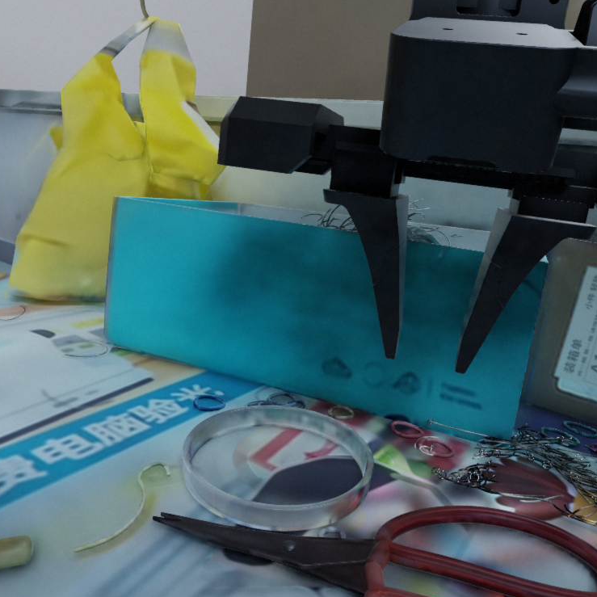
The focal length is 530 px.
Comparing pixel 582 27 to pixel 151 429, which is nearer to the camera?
pixel 582 27

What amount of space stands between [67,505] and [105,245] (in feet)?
0.920

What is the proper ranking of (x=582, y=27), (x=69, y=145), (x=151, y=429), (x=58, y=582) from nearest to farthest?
(x=582, y=27) < (x=58, y=582) < (x=151, y=429) < (x=69, y=145)

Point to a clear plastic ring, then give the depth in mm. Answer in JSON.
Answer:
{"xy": [293, 475], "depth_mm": 243}

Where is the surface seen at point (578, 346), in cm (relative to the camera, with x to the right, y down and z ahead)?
(17.8, 3.0, 33.3)

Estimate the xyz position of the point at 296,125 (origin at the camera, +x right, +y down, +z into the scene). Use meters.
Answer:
(0.000, -0.065, 0.193)

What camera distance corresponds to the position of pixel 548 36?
0.136 m

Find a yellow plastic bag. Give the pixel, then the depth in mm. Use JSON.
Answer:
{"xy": [74, 212], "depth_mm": 459}

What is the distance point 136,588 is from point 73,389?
157 millimetres

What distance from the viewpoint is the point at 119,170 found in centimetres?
47.1

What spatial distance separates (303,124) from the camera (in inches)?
7.60

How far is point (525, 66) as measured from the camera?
0.122 meters

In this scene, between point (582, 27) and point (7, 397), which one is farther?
point (7, 397)

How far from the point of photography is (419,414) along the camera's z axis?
302 mm

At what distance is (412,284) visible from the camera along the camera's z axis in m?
0.292

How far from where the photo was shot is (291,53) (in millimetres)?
966

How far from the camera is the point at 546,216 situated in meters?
0.191

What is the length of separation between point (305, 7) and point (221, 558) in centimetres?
95.7

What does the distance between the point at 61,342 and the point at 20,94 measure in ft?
1.730
